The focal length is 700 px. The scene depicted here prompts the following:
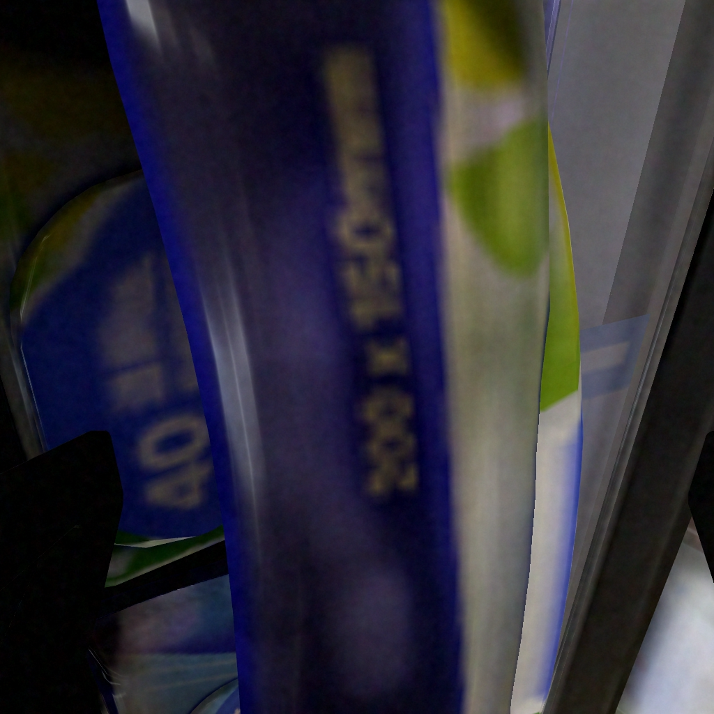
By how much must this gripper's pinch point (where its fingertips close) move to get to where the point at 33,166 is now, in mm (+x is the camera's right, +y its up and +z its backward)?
(-70, 53, -26)

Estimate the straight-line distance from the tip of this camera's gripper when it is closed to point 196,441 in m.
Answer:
0.091

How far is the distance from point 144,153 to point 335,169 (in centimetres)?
1.7

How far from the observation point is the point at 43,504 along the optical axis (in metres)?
0.083

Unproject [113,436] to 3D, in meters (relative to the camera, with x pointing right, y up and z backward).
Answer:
(-0.059, -0.019, -0.169)

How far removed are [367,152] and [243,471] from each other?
0.036 meters

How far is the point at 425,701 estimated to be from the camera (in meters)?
0.097

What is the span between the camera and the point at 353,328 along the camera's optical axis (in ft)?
0.227

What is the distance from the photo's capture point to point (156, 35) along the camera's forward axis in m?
0.054

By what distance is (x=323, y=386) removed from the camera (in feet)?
0.233

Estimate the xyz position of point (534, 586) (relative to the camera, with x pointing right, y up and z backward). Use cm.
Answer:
(2.5, -3.3, -10.0)

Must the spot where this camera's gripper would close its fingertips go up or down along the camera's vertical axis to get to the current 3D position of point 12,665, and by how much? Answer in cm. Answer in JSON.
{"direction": "down", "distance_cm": 2.2}

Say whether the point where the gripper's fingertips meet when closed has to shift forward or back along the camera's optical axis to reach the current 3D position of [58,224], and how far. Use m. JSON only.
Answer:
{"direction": "forward", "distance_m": 0.031}

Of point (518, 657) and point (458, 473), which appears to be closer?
point (458, 473)

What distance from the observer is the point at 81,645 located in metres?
0.095

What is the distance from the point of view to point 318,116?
0.059m

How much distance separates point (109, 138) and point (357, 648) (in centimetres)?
10.8

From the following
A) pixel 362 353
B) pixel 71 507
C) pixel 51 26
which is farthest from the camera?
pixel 51 26

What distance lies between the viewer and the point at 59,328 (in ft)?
0.489

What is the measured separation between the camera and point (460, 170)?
6.5 centimetres

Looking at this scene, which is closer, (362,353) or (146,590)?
(362,353)

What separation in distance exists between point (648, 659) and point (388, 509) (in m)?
0.222

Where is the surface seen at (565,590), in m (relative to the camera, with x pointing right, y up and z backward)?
(0.031, -0.035, -0.103)

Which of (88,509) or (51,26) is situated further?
(51,26)

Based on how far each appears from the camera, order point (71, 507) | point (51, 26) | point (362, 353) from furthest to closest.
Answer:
point (51, 26) > point (71, 507) > point (362, 353)

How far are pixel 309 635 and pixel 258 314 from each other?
0.140 ft

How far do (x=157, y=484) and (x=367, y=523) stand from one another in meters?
0.118
